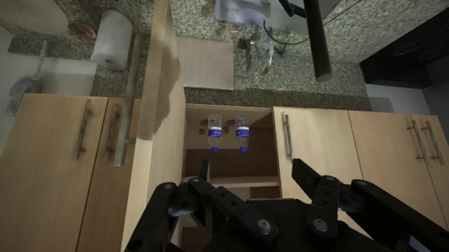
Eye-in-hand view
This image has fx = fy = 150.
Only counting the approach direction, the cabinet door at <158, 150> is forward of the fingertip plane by 4.2 cm.
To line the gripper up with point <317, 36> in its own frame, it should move 17.2 cm right and 19.5 cm up.
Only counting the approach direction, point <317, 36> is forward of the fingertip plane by 18.5 cm.
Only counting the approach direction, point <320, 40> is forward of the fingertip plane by 17.8 cm.
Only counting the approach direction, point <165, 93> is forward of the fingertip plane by 8.9 cm.
